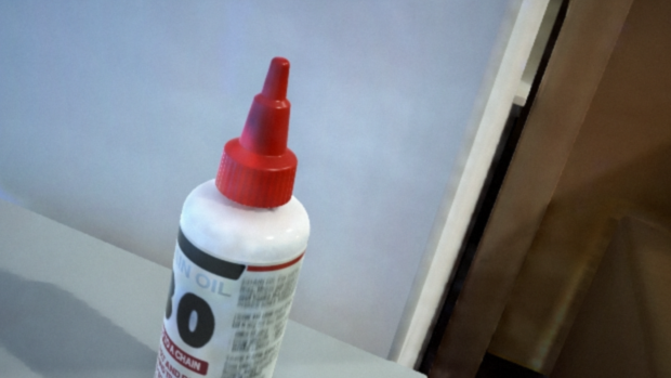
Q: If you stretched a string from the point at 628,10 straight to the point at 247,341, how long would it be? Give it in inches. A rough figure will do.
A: 28
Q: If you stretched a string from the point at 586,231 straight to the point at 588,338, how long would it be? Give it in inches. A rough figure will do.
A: 7
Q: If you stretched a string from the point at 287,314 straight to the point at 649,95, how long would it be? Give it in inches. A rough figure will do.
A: 28
